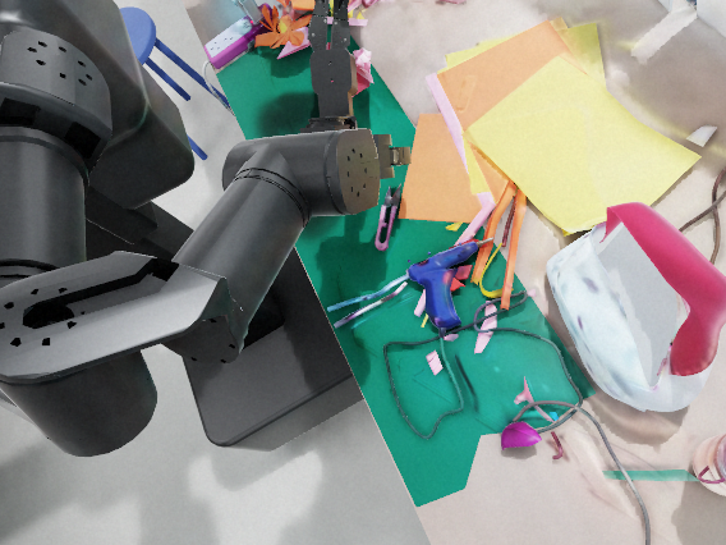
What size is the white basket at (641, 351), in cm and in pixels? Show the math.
True size ≈ 24.0 cm
Edge pixels: (572, 243), (708, 376)
Apparent size = √((708 - 572)² + (376 - 243)²) = 190 px
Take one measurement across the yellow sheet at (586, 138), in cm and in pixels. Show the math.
True size ≈ 21.0 cm
Edge pixels: (529, 199), (621, 103)
Apparent size = √((621 - 529)² + (199 - 103)²) = 133 px
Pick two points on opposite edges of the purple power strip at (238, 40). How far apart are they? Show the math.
True size ≈ 14.4 cm
Edge pixels: (209, 60), (267, 21)
Apparent size = √((267 - 209)² + (60 - 21)²) = 70 px
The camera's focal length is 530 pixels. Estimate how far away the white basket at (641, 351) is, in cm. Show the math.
Depth = focal length × true size / apparent size = 530 × 24.0 / 190 = 66.9 cm
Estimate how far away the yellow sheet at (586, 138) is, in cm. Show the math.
Depth = focal length × true size / apparent size = 530 × 21.0 / 133 = 83.7 cm
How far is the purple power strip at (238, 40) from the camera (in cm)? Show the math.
Depth = focal length × true size / apparent size = 530 × 14.4 / 70 = 109.0 cm
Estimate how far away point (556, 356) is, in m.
0.731
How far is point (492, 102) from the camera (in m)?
0.886
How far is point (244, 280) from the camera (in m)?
0.397
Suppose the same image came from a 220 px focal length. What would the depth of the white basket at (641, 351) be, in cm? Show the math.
Depth = focal length × true size / apparent size = 220 × 24.0 / 190 = 27.8 cm
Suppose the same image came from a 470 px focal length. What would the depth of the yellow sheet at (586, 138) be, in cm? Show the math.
Depth = focal length × true size / apparent size = 470 × 21.0 / 133 = 74.2 cm
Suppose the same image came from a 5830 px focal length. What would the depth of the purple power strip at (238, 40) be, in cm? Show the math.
Depth = focal length × true size / apparent size = 5830 × 14.4 / 70 = 1199.3 cm
